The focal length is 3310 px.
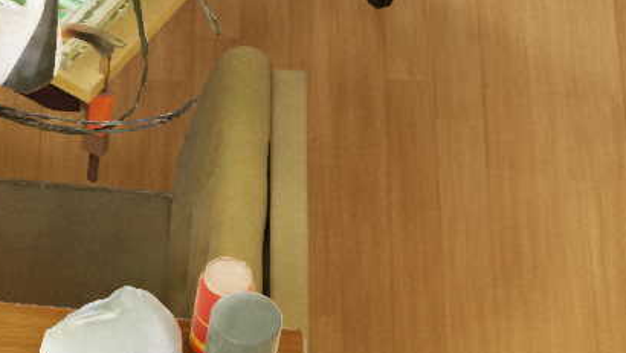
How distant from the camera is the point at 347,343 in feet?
17.252

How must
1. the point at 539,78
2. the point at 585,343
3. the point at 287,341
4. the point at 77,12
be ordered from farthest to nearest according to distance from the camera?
the point at 539,78 > the point at 585,343 > the point at 77,12 > the point at 287,341

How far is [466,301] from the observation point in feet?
17.553

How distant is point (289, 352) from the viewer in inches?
150.30

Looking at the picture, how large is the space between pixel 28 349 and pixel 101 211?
1009 millimetres

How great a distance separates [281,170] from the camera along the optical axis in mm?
4518

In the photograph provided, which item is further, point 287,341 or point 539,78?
point 539,78

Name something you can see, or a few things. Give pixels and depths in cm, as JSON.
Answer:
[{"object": "crumpled plastic bag", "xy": [80, 343], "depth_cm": 369.7}]

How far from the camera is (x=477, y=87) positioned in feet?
18.644

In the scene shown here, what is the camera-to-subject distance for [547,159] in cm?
558.9

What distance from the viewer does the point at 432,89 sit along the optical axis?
5666mm

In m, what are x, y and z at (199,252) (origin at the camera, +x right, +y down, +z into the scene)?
(-0.153, 0.103, 4.452)

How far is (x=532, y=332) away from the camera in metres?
5.325

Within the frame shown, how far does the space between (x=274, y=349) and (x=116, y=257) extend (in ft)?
3.634

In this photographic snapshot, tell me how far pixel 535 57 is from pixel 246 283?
2108mm

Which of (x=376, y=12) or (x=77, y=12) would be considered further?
(x=376, y=12)

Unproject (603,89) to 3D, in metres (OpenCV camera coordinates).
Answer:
(0.502, -0.150, 5.721)

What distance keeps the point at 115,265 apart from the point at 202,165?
22.9 cm
